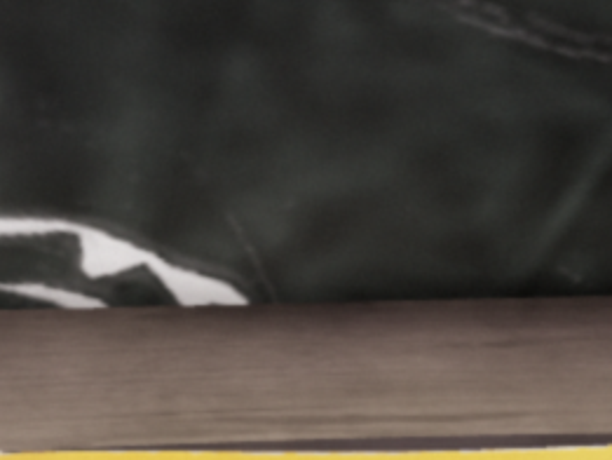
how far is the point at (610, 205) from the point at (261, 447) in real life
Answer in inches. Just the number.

1.8

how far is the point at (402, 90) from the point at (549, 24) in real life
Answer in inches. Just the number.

0.6

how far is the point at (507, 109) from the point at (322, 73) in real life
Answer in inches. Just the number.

0.7

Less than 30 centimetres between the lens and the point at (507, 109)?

yes

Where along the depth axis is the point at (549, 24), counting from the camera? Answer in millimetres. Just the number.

108

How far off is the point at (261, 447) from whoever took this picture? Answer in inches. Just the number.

4.9

